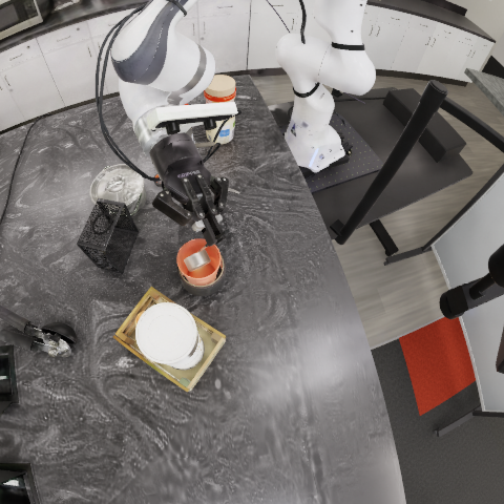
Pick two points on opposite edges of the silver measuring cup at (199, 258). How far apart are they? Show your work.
True size ≈ 4.3 cm
Edges: (187, 267), (207, 253)
Apparent size = sqrt((207 - 187)^2 + (267 - 253)^2) = 24 px
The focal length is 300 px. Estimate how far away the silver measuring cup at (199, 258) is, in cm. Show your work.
Depth = focal length * true size / apparent size = 300 * 4.3 / 24 = 53.8 cm
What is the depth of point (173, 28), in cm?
32.5
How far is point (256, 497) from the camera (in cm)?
40.7
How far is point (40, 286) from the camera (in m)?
0.574
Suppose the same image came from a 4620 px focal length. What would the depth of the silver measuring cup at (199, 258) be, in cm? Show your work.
Depth = focal length * true size / apparent size = 4620 * 4.3 / 24 = 827.8 cm
